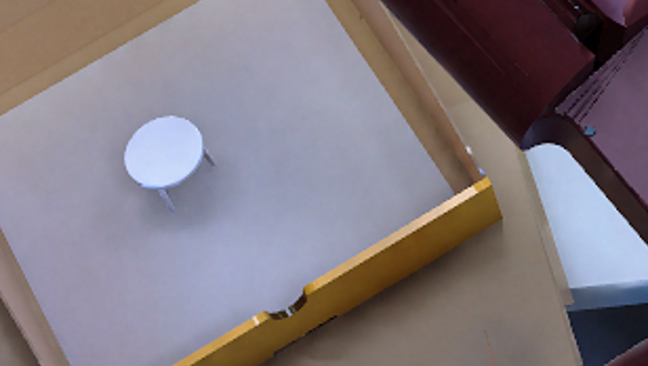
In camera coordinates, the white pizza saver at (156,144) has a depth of 113.4 centimeters.
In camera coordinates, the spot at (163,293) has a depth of 112.3 centimeters.
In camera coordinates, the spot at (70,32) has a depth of 122.9 centimeters.
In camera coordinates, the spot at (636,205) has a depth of 66.0 centimeters.
